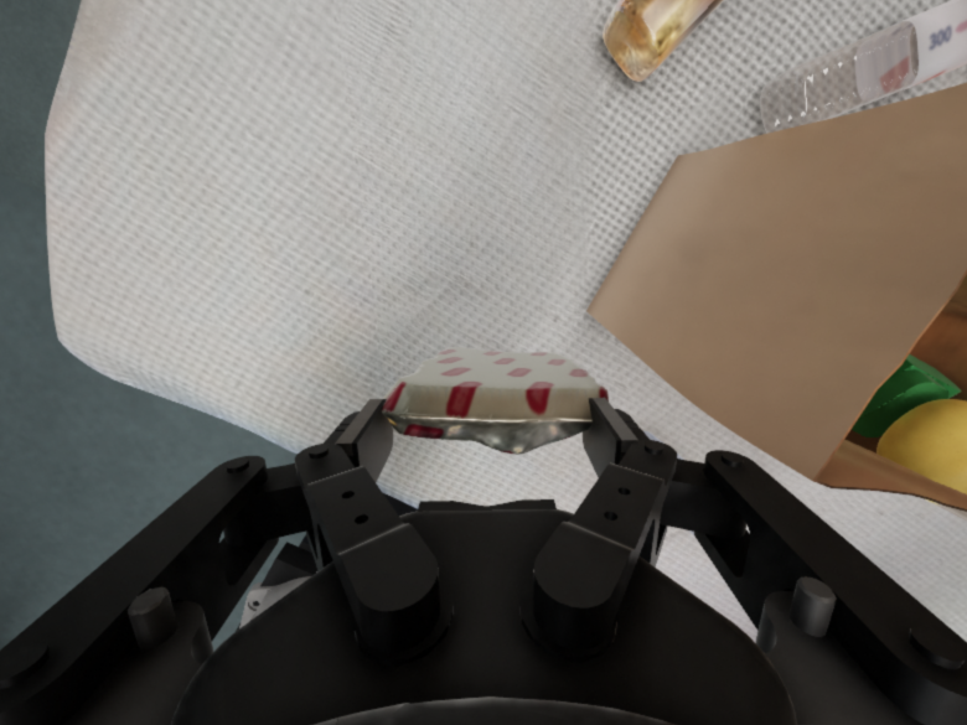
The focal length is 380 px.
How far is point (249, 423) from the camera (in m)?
0.41
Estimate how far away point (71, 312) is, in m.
0.38
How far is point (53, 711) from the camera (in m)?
0.05
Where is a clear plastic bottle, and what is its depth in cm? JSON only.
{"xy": [800, 92], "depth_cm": 29.4}
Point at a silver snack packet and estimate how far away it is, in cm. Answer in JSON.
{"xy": [506, 383], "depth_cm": 14.9}
